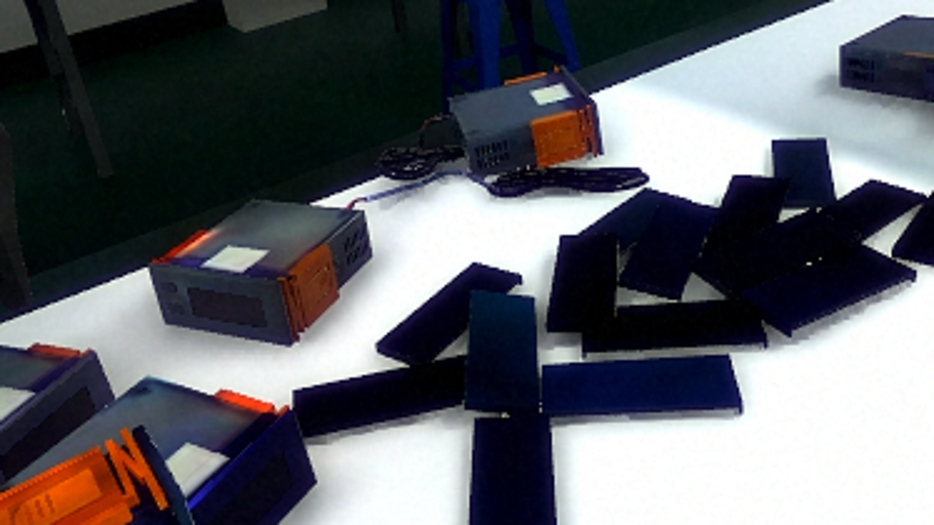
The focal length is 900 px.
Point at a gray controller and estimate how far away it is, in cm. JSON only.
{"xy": [223, 268], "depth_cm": 41.8}
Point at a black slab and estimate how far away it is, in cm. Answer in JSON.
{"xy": [850, 283], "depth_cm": 37.5}
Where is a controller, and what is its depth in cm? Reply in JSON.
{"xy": [565, 116], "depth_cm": 52.3}
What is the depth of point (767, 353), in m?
0.355
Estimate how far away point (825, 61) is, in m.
0.622
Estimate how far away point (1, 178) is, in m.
0.374
